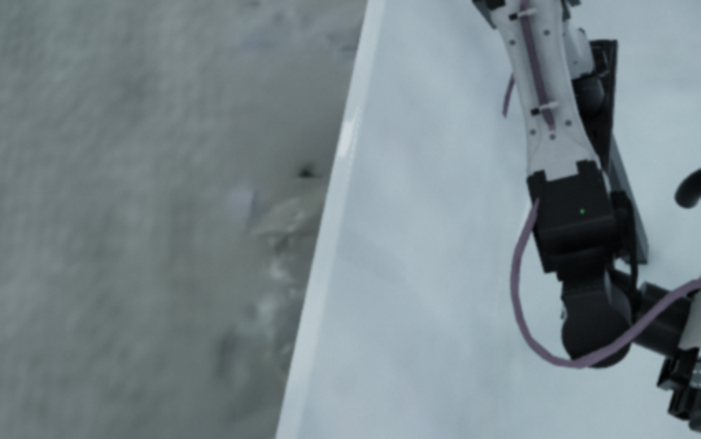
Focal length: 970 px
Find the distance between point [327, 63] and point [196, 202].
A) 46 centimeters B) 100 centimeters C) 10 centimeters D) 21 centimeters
A
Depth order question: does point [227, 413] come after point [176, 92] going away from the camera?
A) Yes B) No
B
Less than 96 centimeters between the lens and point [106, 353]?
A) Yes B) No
B
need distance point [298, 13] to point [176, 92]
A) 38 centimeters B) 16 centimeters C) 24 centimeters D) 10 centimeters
A
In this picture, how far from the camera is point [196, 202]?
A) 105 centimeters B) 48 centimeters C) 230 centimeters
C
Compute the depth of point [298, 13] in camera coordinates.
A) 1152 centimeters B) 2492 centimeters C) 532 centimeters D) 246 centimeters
D
